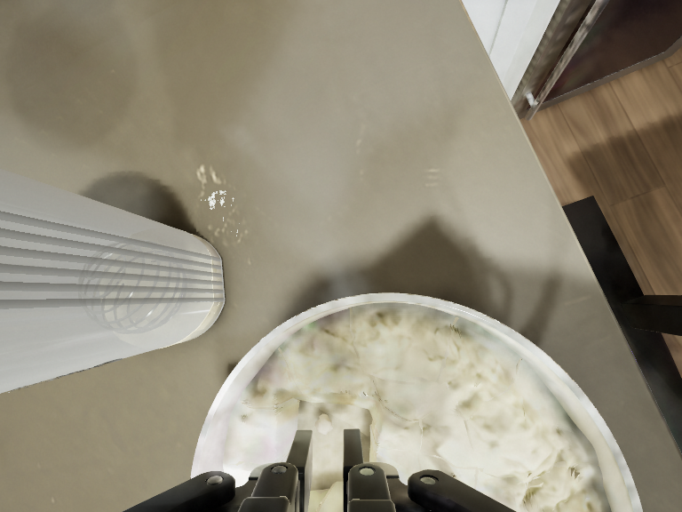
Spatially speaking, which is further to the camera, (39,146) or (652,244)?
(652,244)

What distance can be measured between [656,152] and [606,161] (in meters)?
0.131

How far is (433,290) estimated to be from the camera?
0.201 metres

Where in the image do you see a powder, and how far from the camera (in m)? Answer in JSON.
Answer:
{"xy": [457, 451], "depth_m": 0.140}

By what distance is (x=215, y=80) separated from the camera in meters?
0.245

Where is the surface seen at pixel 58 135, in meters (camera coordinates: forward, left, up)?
(0.268, 0.214, 0.091)

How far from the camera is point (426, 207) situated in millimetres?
207

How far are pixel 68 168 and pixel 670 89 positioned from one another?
4.747ft

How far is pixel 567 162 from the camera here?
3.483 ft

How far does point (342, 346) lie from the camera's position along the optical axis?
15.8 cm

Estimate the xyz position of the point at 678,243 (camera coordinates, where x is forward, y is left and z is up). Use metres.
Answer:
(0.982, -0.933, 0.036)

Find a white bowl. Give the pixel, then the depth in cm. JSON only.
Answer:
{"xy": [599, 437], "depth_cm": 12.1}

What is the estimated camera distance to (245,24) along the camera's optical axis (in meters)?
0.245

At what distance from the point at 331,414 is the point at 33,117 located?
1.032 ft

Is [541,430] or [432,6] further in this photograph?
[432,6]

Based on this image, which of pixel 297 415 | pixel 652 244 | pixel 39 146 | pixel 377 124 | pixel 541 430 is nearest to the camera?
pixel 541 430

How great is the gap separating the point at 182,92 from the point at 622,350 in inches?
12.17

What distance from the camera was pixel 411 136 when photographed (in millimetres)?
213

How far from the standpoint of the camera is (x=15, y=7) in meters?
0.292
